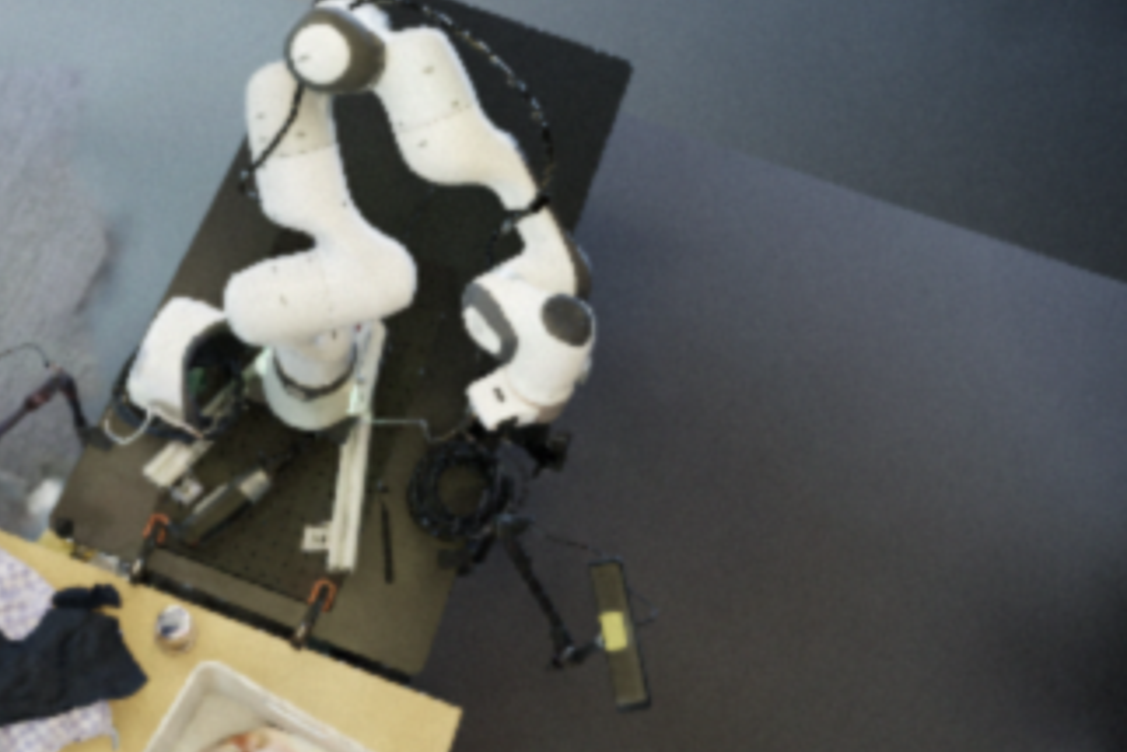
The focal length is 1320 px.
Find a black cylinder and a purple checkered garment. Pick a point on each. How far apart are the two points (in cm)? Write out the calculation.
Black cylinder: at (194, 529), depth: about 194.4 cm
Purple checkered garment: at (15, 585), depth: about 189.7 cm
Gap across the image: about 26.0 cm
Depth gap = 194.4 - 189.7 = 4.7 cm
Straight-line distance = sqrt(gap across the image^2 + depth gap^2) = sqrt(26.0^2 + 4.7^2) = 26.4 cm
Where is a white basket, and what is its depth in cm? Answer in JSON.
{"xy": [218, 694], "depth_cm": 188.3}
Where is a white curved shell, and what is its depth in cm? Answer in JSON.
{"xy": [176, 382], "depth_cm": 193.2}
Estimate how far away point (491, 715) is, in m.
2.674
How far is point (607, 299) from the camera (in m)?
3.131
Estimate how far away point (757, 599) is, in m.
2.828
